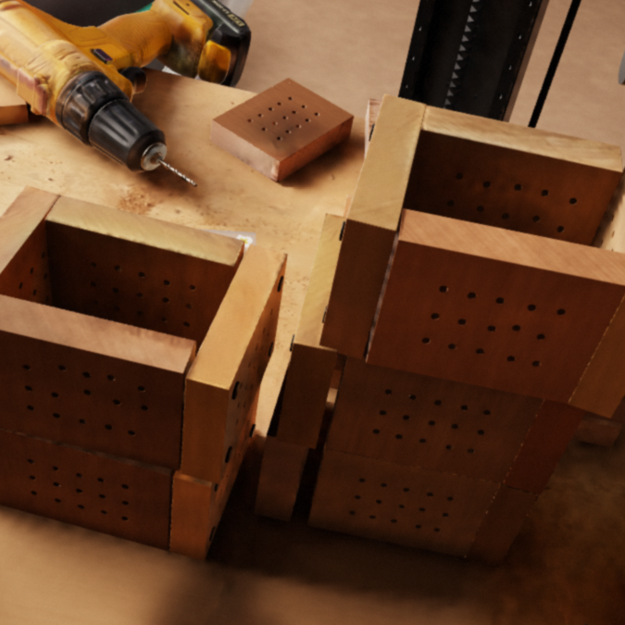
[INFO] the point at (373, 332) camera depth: 39.0 centimeters
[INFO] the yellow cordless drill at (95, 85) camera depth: 67.0 centimeters
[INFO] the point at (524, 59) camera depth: 113.2 centimeters
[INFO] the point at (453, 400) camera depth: 41.6 centimeters
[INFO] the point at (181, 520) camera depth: 45.8 centimeters
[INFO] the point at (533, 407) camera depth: 41.1 centimeters
